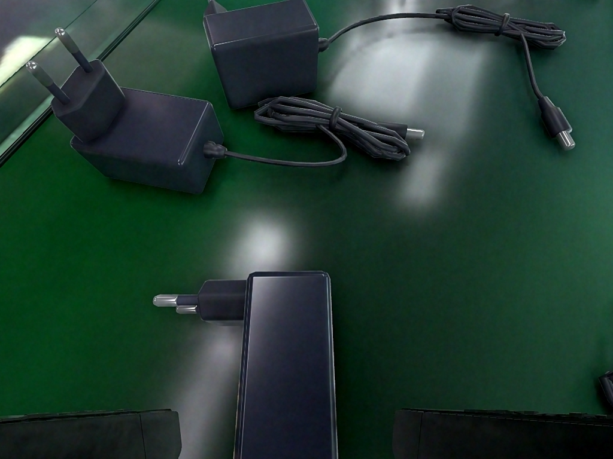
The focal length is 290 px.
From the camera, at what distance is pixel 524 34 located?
0.613 ft

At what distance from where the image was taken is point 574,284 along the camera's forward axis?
130 mm

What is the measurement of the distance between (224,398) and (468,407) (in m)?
0.094

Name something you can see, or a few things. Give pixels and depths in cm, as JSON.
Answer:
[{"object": "black power adapter", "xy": [284, 301], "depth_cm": 8.8}]

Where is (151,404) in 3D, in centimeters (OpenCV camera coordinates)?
(-6.0, 6.7, 11.2)

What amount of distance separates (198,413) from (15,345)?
0.271 ft

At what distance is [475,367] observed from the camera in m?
0.117

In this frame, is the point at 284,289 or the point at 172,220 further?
the point at 172,220

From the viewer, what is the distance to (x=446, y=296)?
12.8cm

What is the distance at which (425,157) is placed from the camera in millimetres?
158

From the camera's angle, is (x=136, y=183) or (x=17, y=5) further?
(x=17, y=5)

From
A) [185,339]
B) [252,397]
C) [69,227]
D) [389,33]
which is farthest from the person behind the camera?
[389,33]

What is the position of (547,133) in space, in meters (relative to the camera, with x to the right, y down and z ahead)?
(0.137, -0.055, 0.165)

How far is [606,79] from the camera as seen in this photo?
0.598ft

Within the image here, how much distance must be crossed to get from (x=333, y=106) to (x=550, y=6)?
0.625 feet

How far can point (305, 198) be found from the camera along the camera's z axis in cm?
14.8

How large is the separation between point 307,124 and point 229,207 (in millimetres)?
61

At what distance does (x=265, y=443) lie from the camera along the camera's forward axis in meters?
0.074
